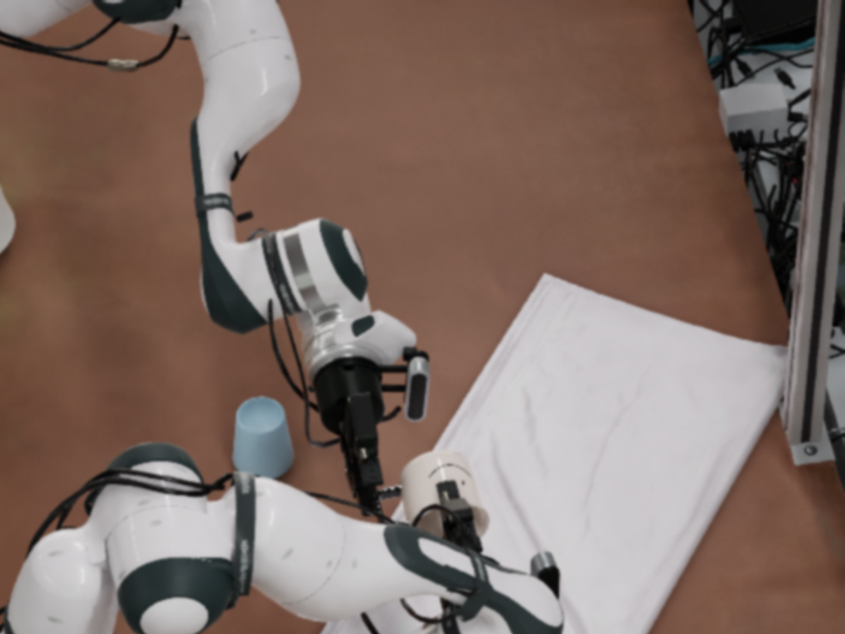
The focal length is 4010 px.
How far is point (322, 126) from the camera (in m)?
5.248
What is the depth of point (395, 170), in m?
5.194
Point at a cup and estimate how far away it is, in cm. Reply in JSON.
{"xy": [254, 453], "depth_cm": 484.9}
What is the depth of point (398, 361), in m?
4.992
